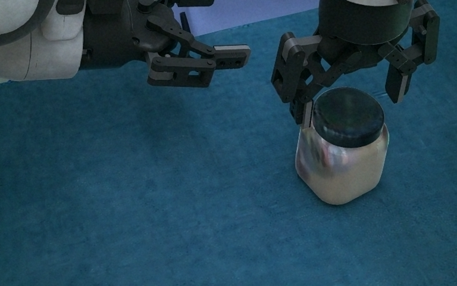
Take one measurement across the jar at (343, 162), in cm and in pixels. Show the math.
Real size ≈ 8.6 cm
Edge pixels: (295, 161), (383, 164)
Size in the image = √((383 - 295)² + (164 - 161)²) = 88 px
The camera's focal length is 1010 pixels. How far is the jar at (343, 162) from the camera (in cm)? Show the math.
Distance from the camera = focal length × real size / size in the image = 1010 × 8.6 / 88 = 98.7 cm
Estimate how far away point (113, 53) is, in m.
0.896
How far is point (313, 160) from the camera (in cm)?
95.1
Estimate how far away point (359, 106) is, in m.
0.934
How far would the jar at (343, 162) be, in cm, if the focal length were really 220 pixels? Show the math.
Distance from the camera = focal length × real size / size in the image = 220 × 8.6 / 88 = 21.5 cm
